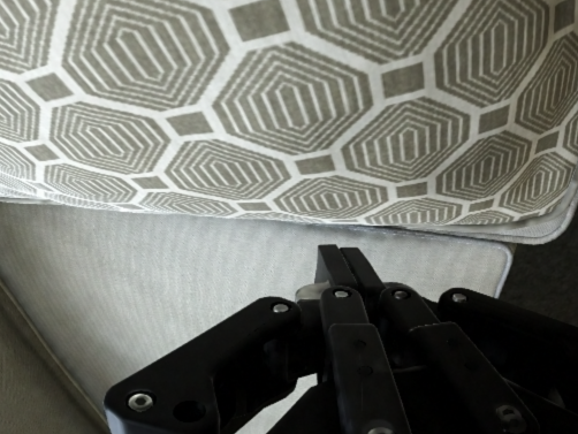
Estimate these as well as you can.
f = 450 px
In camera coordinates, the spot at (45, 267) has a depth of 19 in.
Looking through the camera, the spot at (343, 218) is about 8 in away.
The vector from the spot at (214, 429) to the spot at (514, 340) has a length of 3 in.
